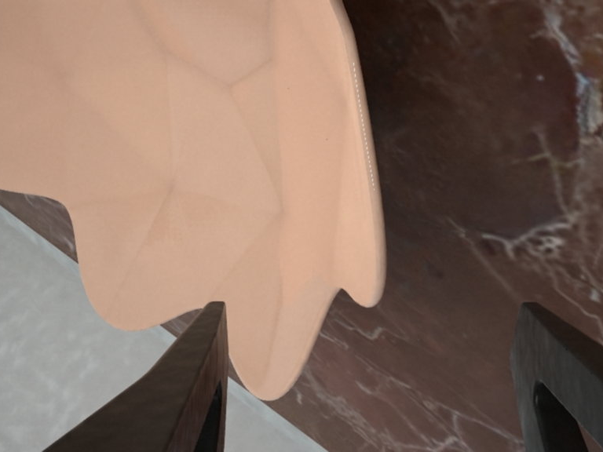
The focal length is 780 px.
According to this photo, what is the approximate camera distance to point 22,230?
60.5 centimetres

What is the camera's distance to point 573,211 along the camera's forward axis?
8.52 inches

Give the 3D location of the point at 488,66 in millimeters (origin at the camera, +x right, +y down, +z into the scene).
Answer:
(49, -42, 207)

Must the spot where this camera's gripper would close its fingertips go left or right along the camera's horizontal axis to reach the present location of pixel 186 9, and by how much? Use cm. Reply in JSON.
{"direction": "left", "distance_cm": 5.2}

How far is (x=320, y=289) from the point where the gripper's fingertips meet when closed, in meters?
0.09

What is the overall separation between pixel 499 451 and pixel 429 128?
5.84 inches

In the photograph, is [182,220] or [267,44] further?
[182,220]

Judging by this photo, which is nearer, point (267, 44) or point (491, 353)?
point (267, 44)

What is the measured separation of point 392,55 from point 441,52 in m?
0.02

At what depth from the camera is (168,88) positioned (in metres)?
0.30

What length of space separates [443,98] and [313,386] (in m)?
0.21

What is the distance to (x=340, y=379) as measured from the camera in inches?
14.53

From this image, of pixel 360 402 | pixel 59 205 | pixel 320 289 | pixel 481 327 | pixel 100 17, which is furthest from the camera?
pixel 59 205

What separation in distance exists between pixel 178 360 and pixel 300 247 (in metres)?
0.14

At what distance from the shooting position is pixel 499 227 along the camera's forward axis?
239 mm

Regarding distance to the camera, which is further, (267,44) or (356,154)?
(267,44)

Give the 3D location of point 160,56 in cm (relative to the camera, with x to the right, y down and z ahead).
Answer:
(-5.3, -6.4, 29.5)

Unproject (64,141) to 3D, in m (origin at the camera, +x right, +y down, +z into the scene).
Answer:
(-0.098, -0.035, 0.322)

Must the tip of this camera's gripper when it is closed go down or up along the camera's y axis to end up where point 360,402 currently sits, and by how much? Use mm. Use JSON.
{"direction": "down", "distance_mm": 64}

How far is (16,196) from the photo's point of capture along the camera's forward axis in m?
0.53

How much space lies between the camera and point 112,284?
316 mm

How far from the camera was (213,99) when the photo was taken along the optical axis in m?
0.28

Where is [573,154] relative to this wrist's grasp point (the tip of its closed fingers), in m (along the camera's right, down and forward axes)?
(0.058, -0.037, 0.061)

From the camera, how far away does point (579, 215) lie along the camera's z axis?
216mm

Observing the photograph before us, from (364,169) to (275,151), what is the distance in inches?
4.05

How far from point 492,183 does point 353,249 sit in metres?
0.06

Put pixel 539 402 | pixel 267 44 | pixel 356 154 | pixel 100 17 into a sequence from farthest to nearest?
pixel 100 17 → pixel 267 44 → pixel 356 154 → pixel 539 402
